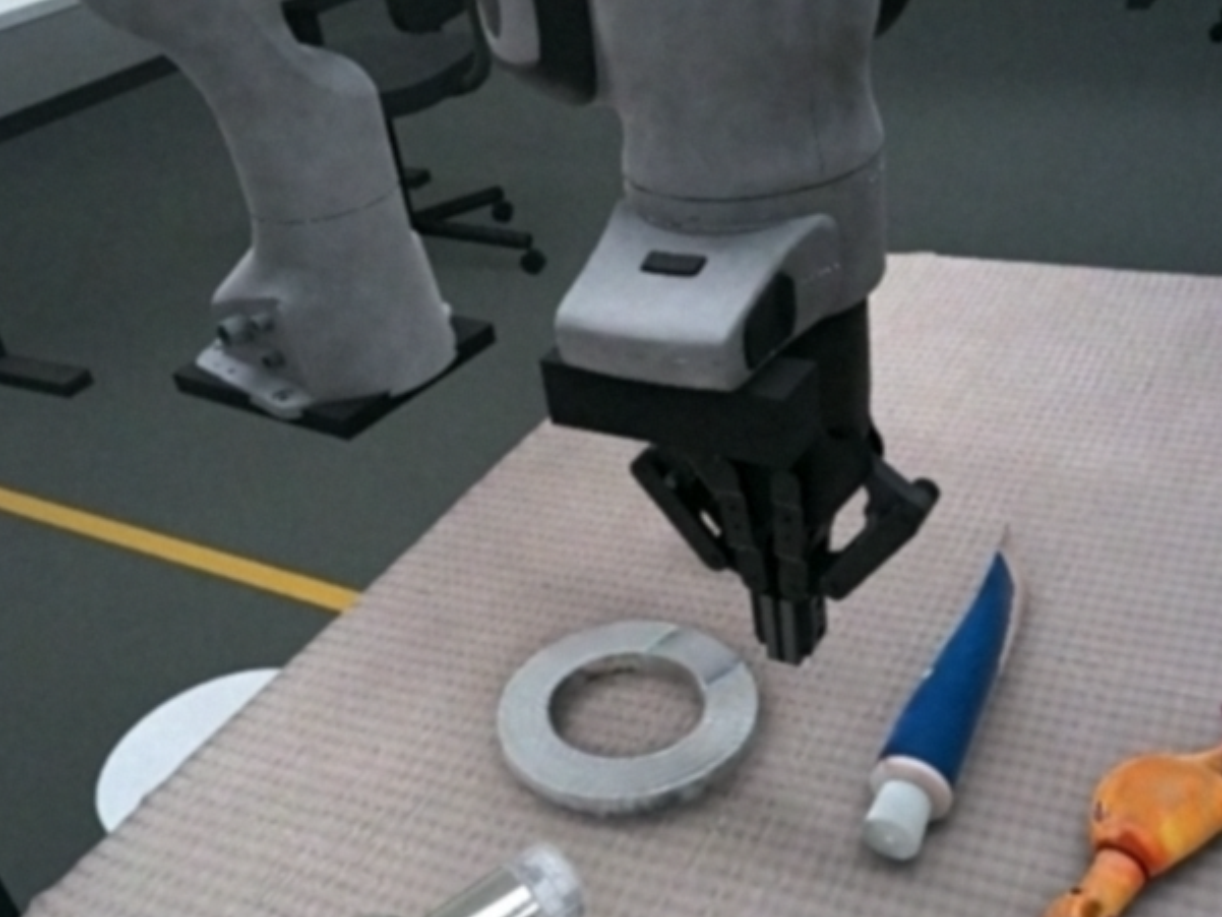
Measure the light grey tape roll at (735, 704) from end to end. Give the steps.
Physical size ≈ 13.0 cm
Opposite edges: (498, 718), (757, 718)
Size in the image = 757 - 498 = 259 px
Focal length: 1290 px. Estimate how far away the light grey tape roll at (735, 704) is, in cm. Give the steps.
Depth = focal length × physical size / size in the image = 1290 × 13.0 / 259 = 64.7 cm
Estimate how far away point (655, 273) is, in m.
0.405
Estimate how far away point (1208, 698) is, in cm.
61.3
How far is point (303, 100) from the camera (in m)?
0.864
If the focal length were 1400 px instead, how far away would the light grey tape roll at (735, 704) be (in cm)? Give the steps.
Depth = focal length × physical size / size in the image = 1400 × 13.0 / 259 = 70.3 cm
